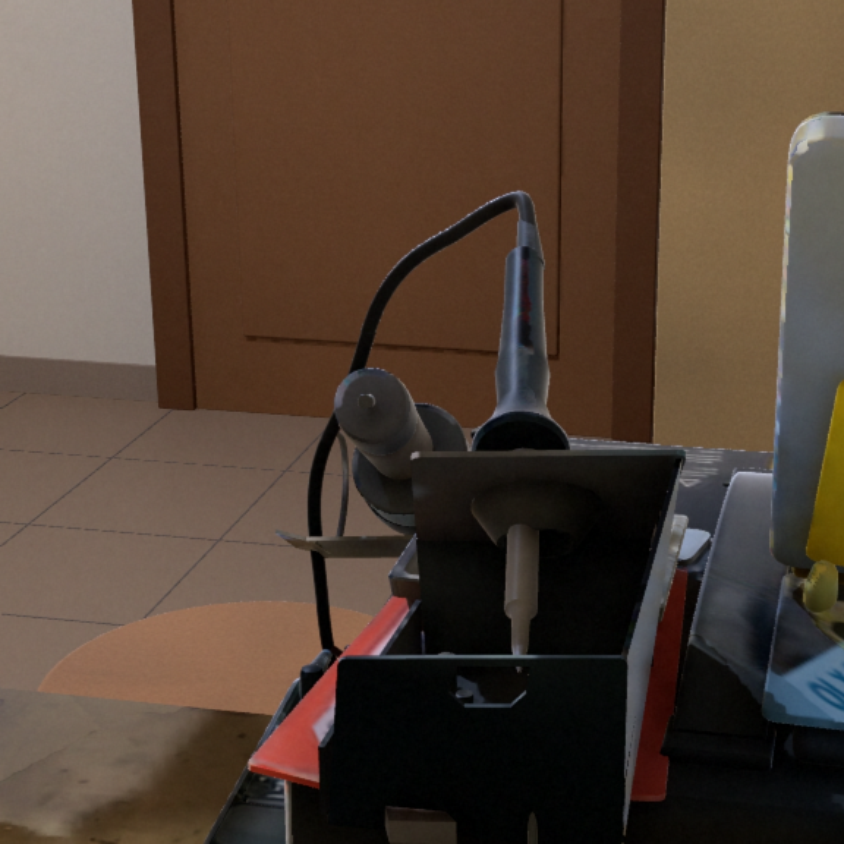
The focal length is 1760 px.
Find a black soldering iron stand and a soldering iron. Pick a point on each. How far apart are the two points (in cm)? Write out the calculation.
Black soldering iron stand: at (613, 572), depth: about 47.4 cm
Soldering iron: at (525, 290), depth: about 51.2 cm
Offset in the image plane: about 8.2 cm
Depth offset = 51.2 - 47.4 = 3.8 cm
Straight-line distance = sqrt(offset in the image plane^2 + depth offset^2) = sqrt(8.2^2 + 3.8^2) = 9.0 cm
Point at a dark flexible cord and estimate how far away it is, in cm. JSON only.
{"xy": [526, 208], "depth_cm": 54.8}
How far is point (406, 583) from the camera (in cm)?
48.6
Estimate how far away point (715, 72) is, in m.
1.935
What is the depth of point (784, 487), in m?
0.452
